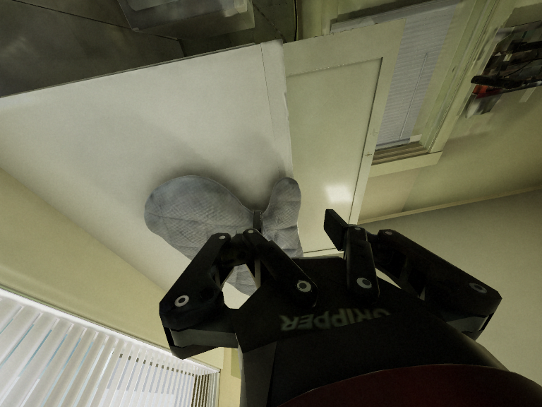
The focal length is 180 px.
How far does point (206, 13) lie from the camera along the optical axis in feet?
1.364

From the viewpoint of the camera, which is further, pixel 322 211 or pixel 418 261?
pixel 322 211

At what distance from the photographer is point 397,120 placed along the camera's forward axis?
1.267 m

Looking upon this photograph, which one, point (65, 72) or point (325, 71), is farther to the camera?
point (325, 71)

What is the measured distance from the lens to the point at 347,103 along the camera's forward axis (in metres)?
0.578

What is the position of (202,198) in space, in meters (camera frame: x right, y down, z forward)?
(-0.081, -0.006, 0.207)

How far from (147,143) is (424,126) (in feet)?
5.913

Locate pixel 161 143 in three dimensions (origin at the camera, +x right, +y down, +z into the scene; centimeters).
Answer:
(-12.5, -6.8, 19.9)

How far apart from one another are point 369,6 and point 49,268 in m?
1.496

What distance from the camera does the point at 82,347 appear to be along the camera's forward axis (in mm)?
239

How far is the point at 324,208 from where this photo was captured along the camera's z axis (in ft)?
2.924

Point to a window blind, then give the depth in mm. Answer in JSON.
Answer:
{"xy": [51, 340], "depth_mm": 209}

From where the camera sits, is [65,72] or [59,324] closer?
[59,324]

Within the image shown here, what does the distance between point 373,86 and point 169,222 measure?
68.0 centimetres

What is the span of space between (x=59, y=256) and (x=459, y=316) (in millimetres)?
389

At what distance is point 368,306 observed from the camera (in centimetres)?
7.0

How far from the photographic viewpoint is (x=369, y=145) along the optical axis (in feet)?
2.193

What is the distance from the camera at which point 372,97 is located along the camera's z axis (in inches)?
22.38
